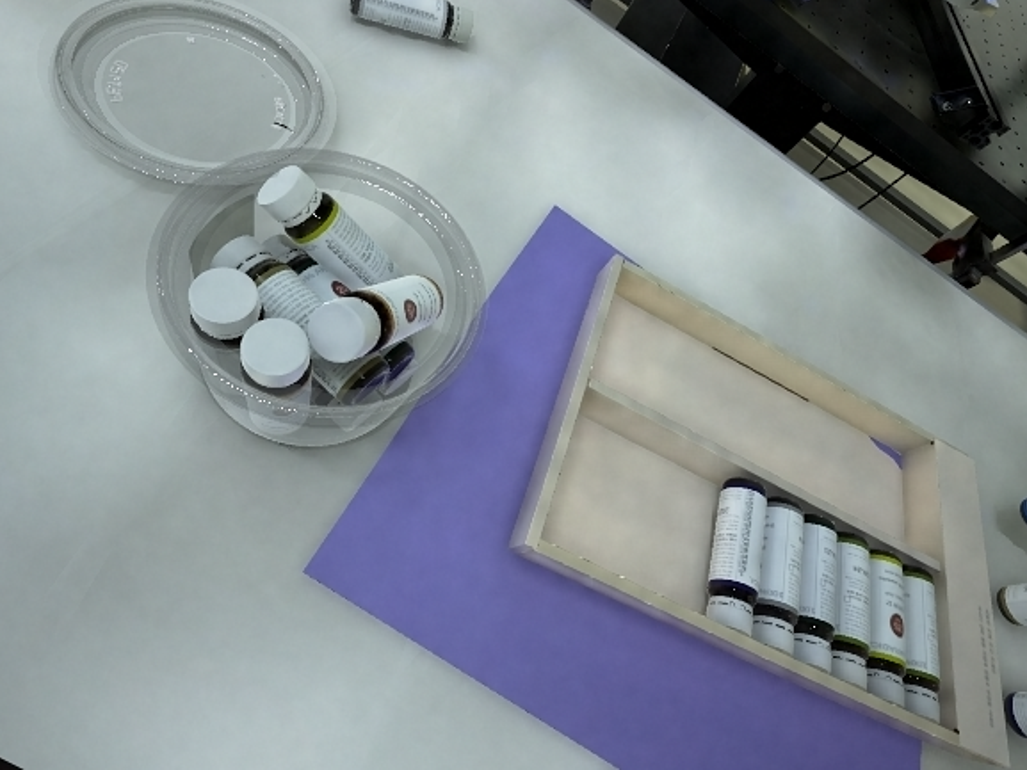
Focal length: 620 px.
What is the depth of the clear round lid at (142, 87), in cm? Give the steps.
Physical span ≈ 13.0 cm
Opposite edges: (55, 112), (302, 42)
Span in the image = √((302 - 55)² + (112 - 42)²) = 257 px
Depth = focal length × physical span / span in the image = 620 × 13.0 / 257 = 31.4 cm
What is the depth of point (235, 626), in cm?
23.7
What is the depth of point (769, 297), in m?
0.453
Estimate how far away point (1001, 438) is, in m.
0.492
